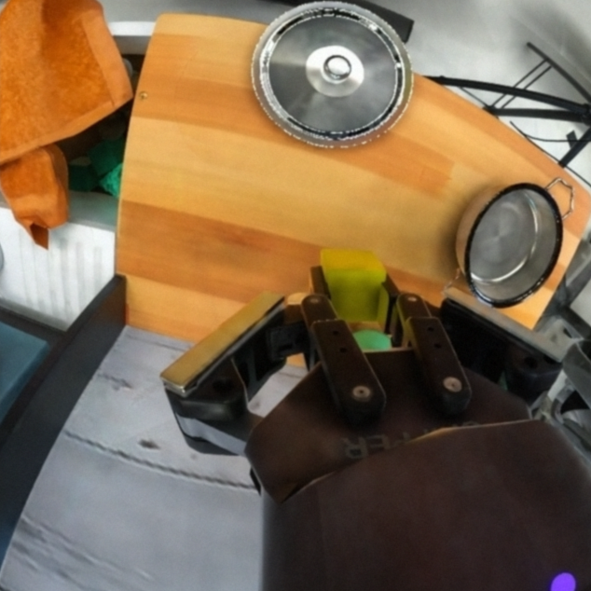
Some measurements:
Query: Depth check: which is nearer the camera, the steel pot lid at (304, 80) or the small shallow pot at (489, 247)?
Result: the steel pot lid
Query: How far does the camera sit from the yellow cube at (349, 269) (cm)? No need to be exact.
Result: 14cm
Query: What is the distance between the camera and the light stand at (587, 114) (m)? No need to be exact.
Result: 0.28m
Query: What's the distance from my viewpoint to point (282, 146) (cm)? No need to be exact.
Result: 18cm
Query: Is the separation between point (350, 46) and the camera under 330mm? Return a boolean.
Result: true
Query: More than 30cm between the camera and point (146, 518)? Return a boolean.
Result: false
